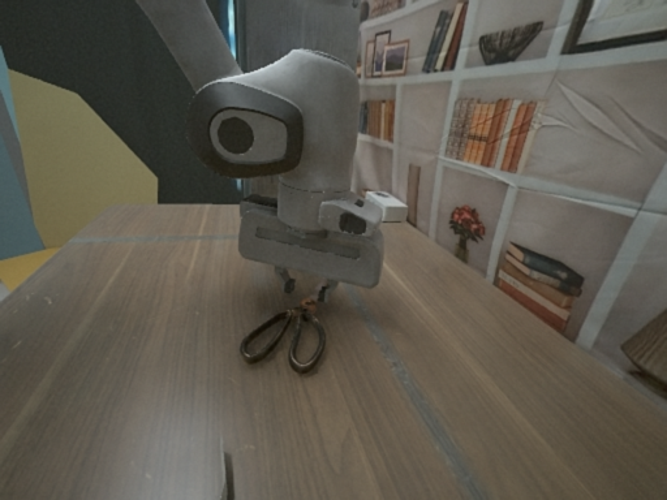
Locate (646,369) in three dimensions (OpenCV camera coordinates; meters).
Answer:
(0.358, 0.136, 0.338)

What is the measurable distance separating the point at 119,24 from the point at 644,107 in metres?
1.94

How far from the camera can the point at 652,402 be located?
0.33m

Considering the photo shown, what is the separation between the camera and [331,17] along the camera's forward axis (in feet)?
5.55

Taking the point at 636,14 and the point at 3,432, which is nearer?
the point at 3,432

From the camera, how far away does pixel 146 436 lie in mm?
251

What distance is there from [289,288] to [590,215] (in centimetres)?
40.6

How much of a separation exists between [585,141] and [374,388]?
1.314ft

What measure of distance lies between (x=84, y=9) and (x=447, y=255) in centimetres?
191.7

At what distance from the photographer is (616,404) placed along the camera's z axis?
1.073 ft

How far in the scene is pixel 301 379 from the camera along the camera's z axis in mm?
317

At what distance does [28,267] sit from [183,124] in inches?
42.66

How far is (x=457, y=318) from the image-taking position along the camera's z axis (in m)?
0.44

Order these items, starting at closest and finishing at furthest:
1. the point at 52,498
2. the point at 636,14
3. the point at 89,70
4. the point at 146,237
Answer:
1. the point at 52,498
2. the point at 636,14
3. the point at 146,237
4. the point at 89,70

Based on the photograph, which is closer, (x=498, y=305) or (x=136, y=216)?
(x=498, y=305)

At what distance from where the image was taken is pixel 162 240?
0.57 m

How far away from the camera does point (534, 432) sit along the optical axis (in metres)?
0.29

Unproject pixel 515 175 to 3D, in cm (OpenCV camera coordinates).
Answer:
(29.0, -11.9, 47.1)

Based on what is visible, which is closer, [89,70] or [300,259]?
[300,259]

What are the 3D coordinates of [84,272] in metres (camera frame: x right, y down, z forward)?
(-0.383, 0.035, 0.454)

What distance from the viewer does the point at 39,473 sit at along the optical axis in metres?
0.22

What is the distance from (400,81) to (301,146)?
0.58m

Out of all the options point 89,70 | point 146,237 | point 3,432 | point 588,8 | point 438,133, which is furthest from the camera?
point 89,70
